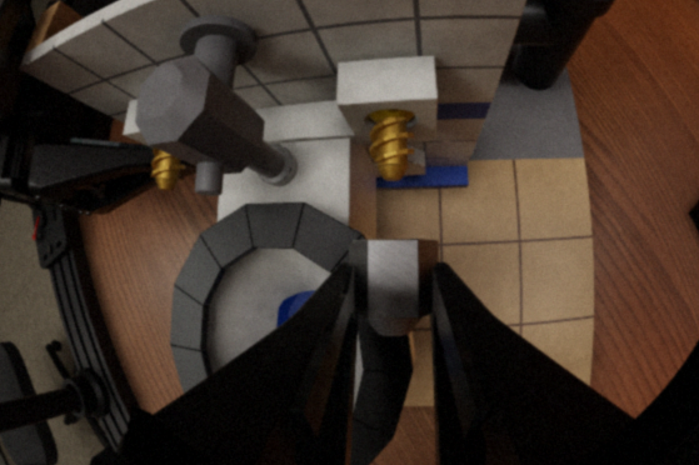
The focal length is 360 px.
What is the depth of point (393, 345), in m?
0.106
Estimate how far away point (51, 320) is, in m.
1.128
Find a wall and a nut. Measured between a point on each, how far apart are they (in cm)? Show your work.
Wall: pixel (220, 68), depth ~ 7.7 cm
Nut: pixel (404, 275), depth ~ 8.7 cm
Offset in the image plane ~ 6.7 cm
Depth offset = 8.7 - 7.7 = 1.0 cm
Straight-line distance = sqrt(offset in the image plane**2 + depth offset**2) = sqrt(6.7**2 + 1.0**2) = 6.8 cm
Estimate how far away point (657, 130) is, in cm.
24.1
